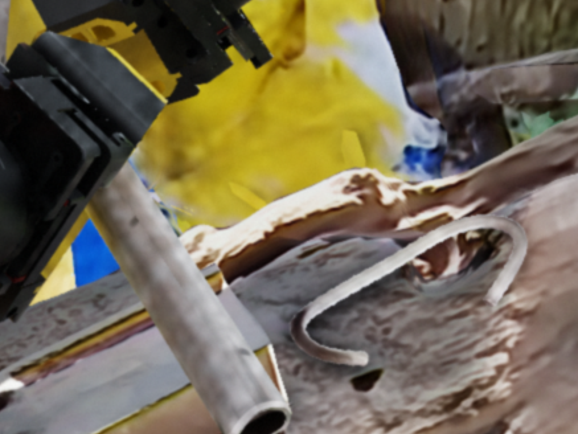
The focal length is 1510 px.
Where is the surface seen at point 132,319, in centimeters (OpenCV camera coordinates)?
(-7.9, 5.2, 76.1)

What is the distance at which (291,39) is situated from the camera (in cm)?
136.1

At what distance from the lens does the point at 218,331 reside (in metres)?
0.59

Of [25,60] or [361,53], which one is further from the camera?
[361,53]

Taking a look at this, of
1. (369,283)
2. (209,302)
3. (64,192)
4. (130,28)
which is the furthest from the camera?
(369,283)

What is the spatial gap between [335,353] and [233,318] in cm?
6.4

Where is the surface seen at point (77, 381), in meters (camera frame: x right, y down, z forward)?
(-0.105, 0.081, 0.749)

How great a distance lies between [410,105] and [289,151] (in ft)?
0.50

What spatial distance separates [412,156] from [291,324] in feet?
1.98

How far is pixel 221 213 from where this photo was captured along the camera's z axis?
151.0cm

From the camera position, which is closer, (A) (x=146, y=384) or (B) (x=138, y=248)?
(B) (x=138, y=248)

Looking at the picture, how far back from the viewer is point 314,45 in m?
1.35

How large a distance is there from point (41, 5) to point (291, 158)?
812mm

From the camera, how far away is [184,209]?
146.6 centimetres

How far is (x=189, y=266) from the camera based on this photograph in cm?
61.7

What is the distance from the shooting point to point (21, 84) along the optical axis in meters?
0.56

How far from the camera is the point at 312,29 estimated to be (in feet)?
4.39
